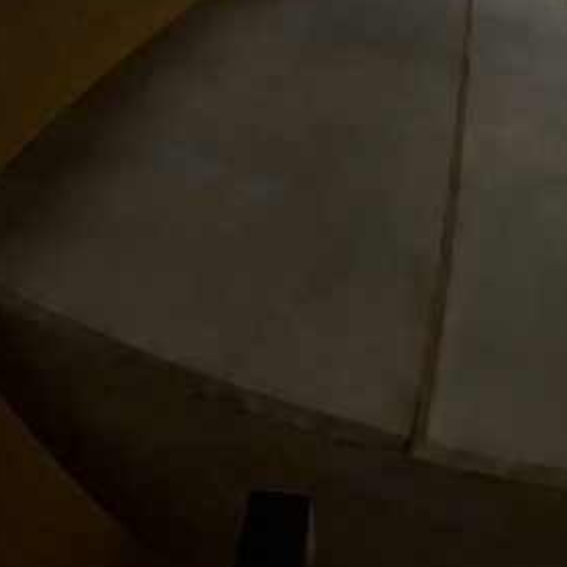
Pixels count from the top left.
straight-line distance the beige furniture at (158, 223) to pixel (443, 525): 13.5 cm
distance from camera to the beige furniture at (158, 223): 14.2 cm
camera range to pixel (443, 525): 16.2 cm
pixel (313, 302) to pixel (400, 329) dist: 2.3 cm
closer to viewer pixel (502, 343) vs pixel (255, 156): pixel (502, 343)
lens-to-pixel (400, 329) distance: 12.9 cm
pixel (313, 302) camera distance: 13.2 cm
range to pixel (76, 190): 14.6 cm
